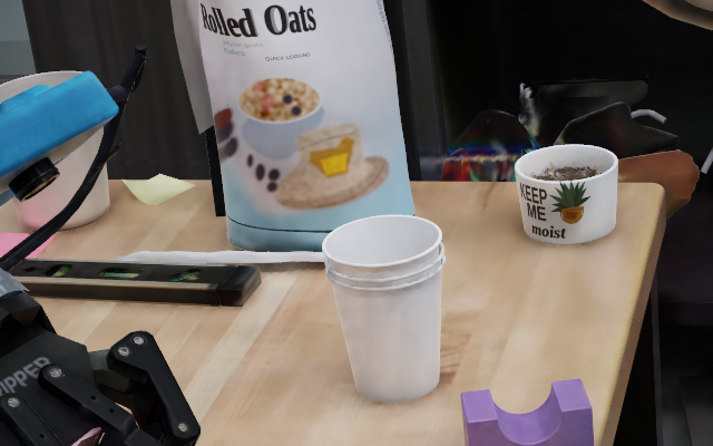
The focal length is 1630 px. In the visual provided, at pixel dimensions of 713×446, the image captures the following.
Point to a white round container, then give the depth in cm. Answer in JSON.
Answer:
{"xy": [568, 207], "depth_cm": 126.0}

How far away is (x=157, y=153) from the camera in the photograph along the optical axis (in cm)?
177.2

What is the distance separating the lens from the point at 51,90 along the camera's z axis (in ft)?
2.165

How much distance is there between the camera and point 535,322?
1164 millimetres

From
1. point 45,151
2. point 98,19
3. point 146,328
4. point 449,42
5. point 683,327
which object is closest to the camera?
point 45,151

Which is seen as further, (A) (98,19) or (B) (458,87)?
(B) (458,87)

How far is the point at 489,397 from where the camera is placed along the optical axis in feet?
3.267

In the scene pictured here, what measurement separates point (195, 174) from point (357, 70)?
577 millimetres

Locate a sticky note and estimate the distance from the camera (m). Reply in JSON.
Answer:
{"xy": [156, 185], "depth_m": 1.489}

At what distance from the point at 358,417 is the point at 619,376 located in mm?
181

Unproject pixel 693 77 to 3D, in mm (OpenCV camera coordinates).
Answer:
(426, -184, 2060)

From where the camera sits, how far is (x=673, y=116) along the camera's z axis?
2.088m

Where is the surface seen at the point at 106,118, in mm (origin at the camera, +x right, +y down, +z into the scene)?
(-103, -43, 673)

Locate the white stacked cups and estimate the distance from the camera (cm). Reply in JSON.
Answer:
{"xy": [387, 356], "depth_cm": 106.2}

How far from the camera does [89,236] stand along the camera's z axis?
1.397m

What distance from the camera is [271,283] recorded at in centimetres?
127.1

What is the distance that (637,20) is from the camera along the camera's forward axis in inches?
80.77

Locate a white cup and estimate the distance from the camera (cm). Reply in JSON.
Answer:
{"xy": [394, 234], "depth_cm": 110.1}

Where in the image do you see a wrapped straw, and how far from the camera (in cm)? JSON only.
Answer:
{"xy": [273, 255], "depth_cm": 128.7}

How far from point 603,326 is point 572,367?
0.062 meters

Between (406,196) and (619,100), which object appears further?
(619,100)

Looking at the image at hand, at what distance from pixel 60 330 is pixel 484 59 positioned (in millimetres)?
928
